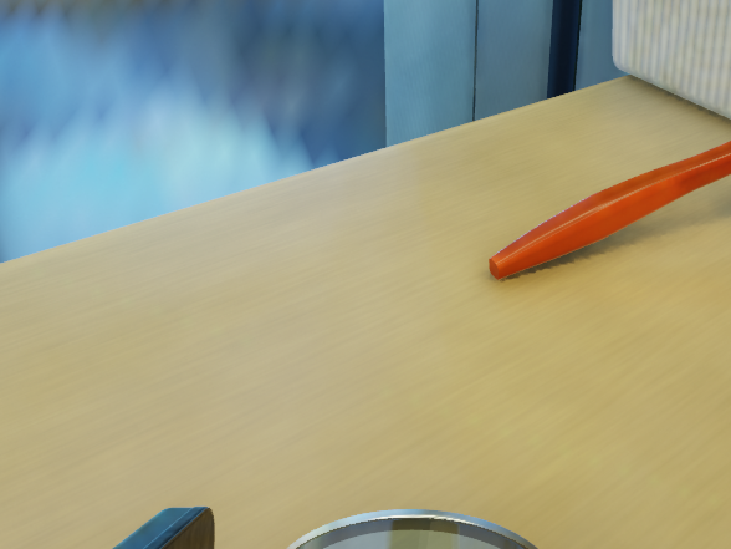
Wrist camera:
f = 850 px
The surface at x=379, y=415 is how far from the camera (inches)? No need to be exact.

9 inches

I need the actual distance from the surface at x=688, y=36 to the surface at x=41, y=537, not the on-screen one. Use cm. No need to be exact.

35 centimeters

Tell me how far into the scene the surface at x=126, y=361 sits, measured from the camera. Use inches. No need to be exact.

10 inches

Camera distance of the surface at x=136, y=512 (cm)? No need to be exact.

20 centimeters

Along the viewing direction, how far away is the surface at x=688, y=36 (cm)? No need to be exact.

40 centimeters

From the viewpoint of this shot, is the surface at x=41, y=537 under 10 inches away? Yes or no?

yes

